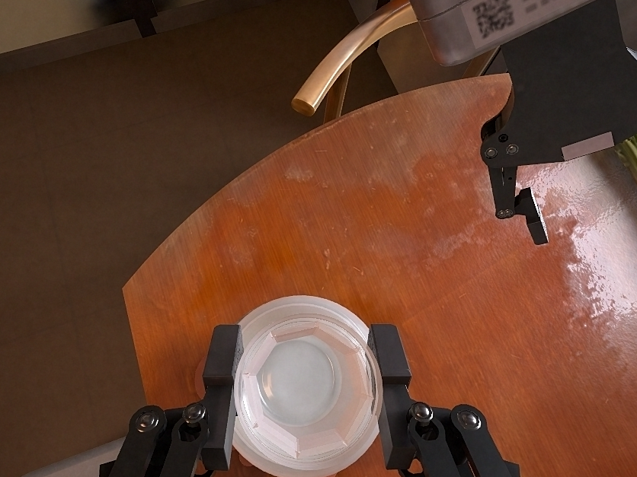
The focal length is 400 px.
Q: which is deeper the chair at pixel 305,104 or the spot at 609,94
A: The chair at pixel 305,104.
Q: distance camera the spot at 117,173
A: 130.5cm.
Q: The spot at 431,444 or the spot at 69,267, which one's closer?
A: The spot at 431,444.
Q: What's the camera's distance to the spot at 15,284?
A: 116.2cm.
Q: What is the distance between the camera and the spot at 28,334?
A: 111.8cm.
